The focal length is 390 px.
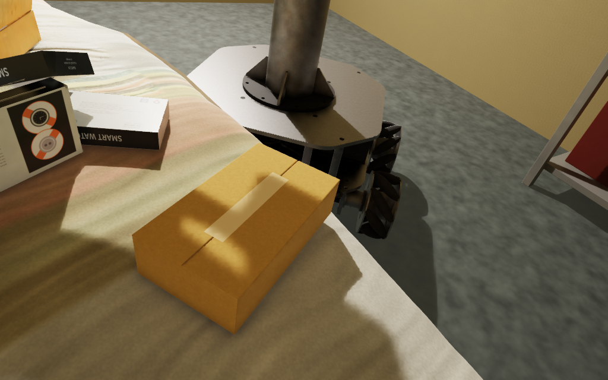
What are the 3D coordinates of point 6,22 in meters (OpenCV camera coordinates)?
(-0.482, -0.271, 0.635)

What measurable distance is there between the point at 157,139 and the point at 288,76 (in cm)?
51.6

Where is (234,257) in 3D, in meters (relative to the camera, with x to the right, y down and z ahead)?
(-0.062, 0.060, 0.348)

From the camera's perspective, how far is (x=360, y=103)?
1069mm

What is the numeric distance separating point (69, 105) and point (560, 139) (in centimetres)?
145.2

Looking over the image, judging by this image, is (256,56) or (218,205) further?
(256,56)

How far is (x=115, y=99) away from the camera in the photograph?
1.865 feet

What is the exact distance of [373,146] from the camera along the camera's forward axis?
4.048 feet

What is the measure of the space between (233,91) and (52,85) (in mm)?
581

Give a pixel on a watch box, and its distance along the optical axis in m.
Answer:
[100,111], 0.539 m

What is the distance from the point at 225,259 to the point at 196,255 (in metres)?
0.026

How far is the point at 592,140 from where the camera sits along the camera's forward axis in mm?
1351

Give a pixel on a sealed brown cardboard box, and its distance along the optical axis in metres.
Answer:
[184,257], 0.340 metres

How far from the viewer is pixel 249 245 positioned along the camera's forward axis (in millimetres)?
362

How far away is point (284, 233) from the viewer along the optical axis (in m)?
0.381

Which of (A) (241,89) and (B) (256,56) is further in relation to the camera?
(B) (256,56)

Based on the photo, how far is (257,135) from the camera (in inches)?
45.13

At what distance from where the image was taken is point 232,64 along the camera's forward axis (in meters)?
1.126

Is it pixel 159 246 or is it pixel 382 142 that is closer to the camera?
pixel 159 246
